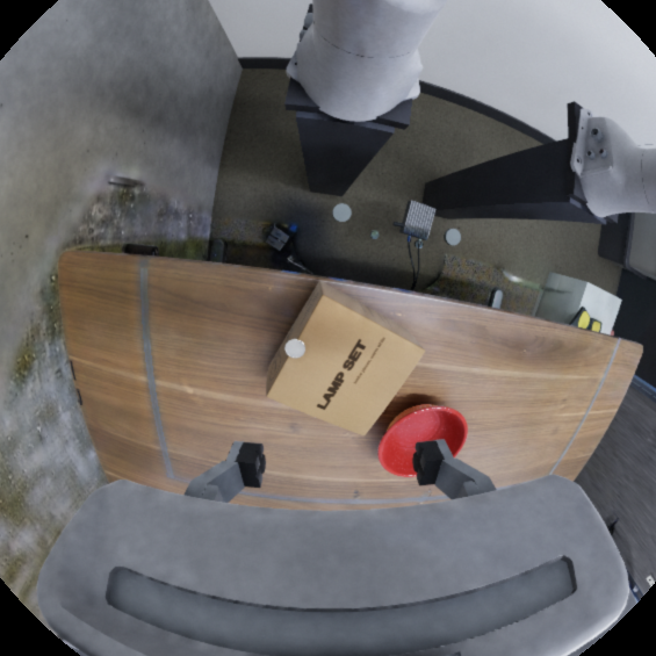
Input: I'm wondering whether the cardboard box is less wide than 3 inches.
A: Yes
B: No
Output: B
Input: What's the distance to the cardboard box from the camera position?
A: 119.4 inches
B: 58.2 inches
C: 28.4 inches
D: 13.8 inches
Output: D
